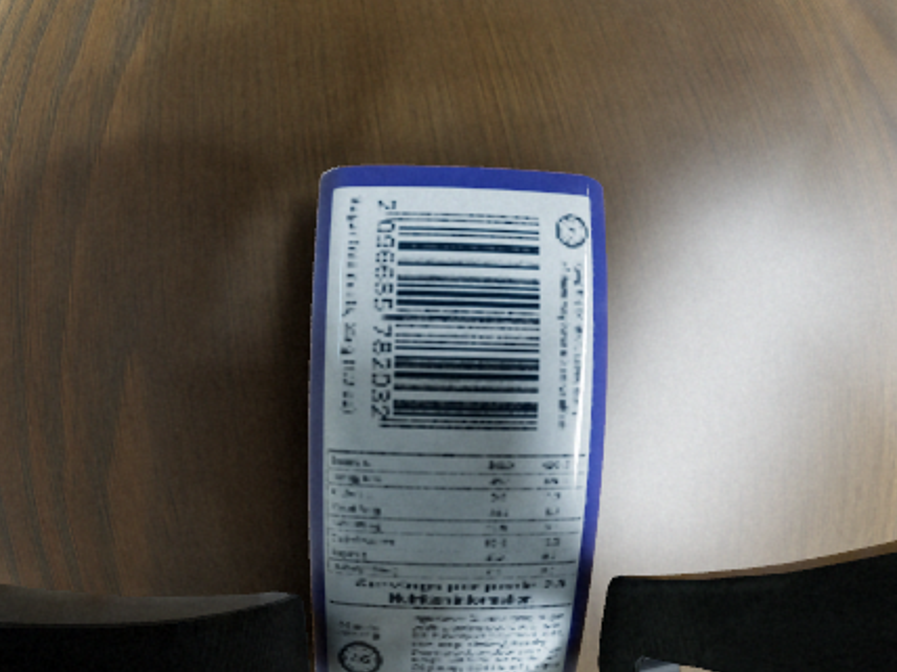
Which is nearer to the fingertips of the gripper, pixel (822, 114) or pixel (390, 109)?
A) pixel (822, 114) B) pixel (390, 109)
B) pixel (390, 109)
